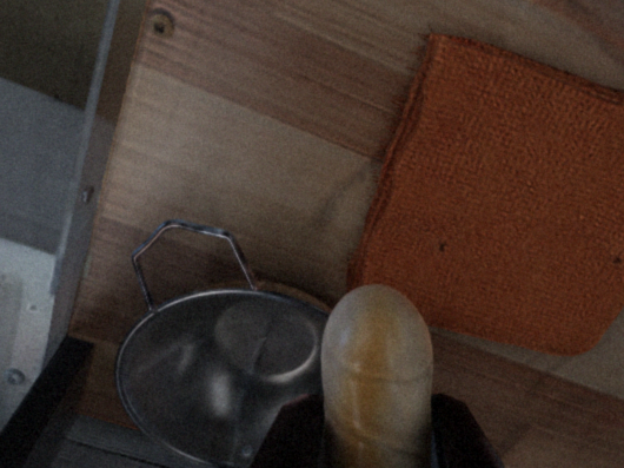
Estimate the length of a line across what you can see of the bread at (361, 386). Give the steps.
Real size ~ 2.8 cm
Edge pixels: (322, 386), (432, 386)
Size in pixels = 432 - 322 = 110 px
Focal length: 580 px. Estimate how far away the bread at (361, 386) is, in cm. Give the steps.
Distance from the camera = focal length * real size / size in pixels = 580 * 2.8 / 110 = 14.8 cm
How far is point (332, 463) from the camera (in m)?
0.155
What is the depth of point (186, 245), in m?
0.210
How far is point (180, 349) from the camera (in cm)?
22.7
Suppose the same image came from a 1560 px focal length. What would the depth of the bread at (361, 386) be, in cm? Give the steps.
Distance from the camera = focal length * real size / size in pixels = 1560 * 2.8 / 110 = 39.7 cm
